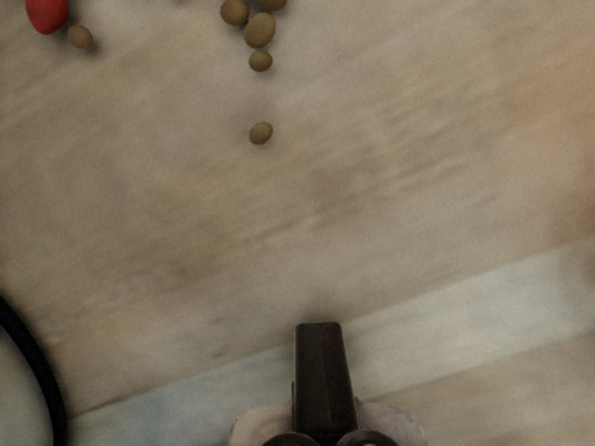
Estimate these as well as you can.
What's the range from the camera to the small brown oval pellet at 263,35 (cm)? 8.7cm
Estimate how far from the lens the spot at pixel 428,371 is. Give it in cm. 12.4cm
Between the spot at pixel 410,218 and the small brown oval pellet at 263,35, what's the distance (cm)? 4.9cm
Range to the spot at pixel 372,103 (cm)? 9.4cm
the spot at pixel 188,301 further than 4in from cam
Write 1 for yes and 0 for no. 1
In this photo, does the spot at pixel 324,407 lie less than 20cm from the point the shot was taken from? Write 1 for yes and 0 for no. 1
